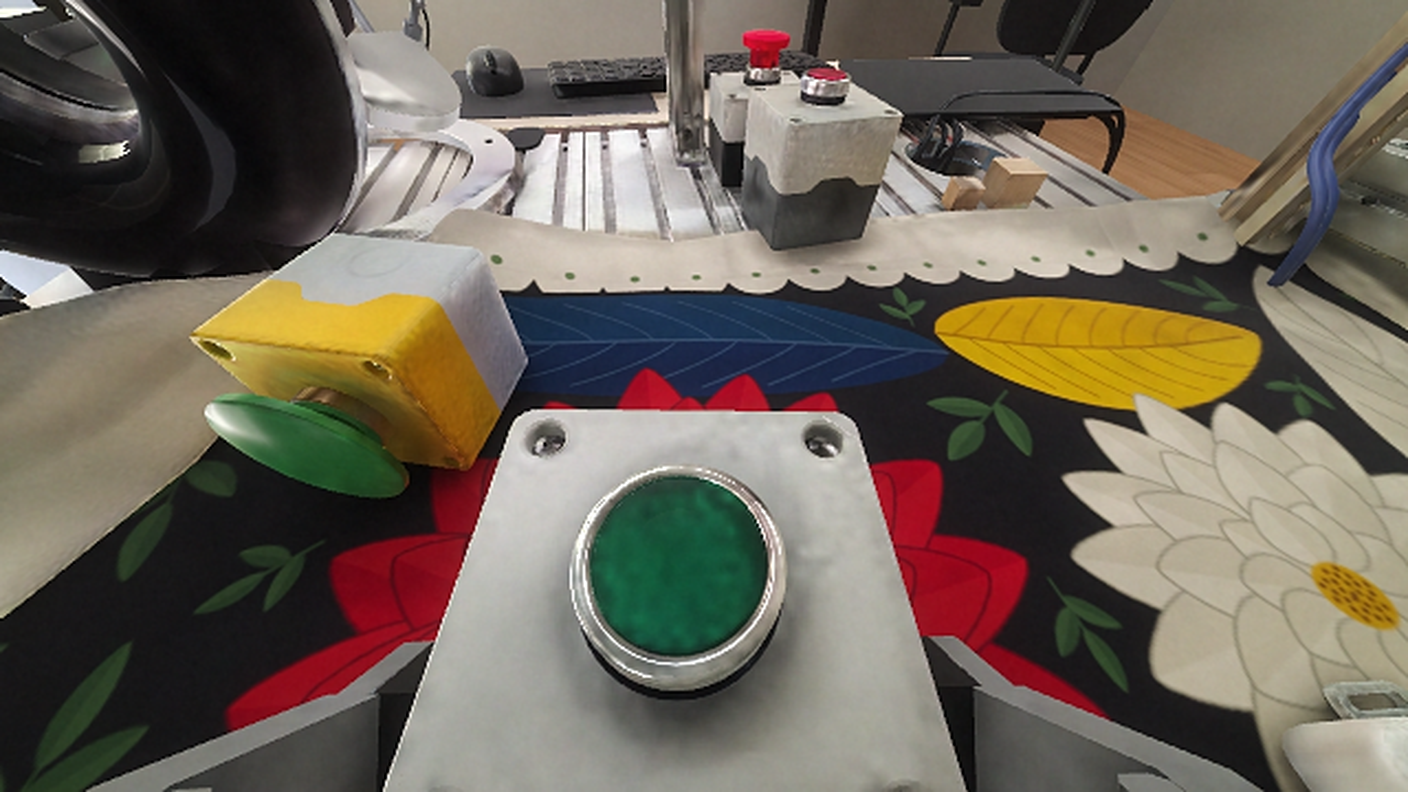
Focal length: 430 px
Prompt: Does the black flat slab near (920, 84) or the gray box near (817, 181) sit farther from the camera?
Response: The black flat slab.

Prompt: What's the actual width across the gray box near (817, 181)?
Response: 9.8 cm.

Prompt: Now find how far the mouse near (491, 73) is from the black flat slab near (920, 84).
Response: 49.9 cm.

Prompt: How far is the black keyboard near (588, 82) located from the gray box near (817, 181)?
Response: 37.7 cm.

